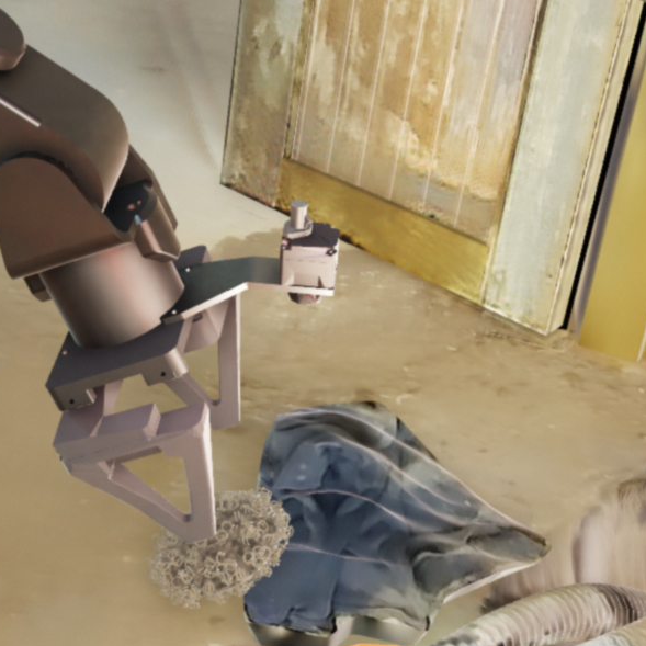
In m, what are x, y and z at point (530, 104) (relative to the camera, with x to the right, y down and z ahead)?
(0.137, -0.144, 0.971)

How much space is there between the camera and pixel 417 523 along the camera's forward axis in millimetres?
795

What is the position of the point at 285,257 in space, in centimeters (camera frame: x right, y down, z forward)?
(-1.7, -2.9, 64.9)

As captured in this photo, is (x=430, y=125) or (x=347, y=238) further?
(x=347, y=238)

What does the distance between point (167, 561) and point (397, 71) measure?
443 millimetres

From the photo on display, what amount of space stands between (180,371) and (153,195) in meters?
0.083

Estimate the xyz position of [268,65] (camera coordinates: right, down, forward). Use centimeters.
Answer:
(-4.1, -19.2, 109.8)

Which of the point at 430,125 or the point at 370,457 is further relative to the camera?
the point at 430,125

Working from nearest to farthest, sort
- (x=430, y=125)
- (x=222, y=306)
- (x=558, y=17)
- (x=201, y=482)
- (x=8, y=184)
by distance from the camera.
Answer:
(x=8, y=184) < (x=201, y=482) < (x=222, y=306) < (x=558, y=17) < (x=430, y=125)

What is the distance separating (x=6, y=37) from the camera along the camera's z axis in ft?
2.024

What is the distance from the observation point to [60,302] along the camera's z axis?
0.658m

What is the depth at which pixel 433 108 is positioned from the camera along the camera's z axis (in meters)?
1.028

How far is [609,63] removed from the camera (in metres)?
0.926

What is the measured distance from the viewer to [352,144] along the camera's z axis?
3.547 ft

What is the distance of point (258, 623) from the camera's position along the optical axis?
70.8 centimetres

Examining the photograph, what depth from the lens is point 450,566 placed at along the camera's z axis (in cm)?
77.1

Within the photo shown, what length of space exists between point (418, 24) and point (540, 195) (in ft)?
0.483

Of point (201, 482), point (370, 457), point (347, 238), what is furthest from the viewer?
point (347, 238)

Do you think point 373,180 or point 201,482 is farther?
point 373,180

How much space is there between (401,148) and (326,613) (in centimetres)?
43.1

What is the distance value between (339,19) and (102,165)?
46.8cm

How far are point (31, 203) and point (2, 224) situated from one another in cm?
1.7

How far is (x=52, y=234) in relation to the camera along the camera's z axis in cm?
62.4
